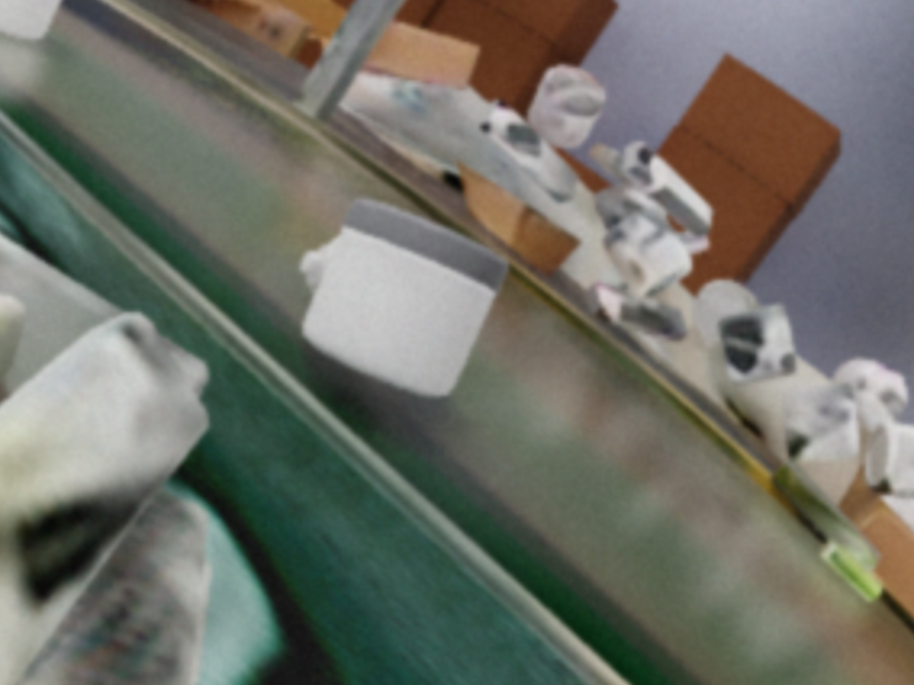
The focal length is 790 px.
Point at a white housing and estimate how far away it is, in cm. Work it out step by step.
Location: (387, 316)
Edge pixels: (356, 369), (427, 219)
Size in the image = sqrt((427 - 356)**2 + (369 - 219)**2) = 166 px
Actual size ~ 5.2 cm
Distance from the camera = focal length * actual size / size in the image = 790 * 5.2 / 166 = 24.7 cm
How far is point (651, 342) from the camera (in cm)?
64.8
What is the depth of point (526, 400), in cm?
36.9
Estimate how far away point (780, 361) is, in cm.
54.9
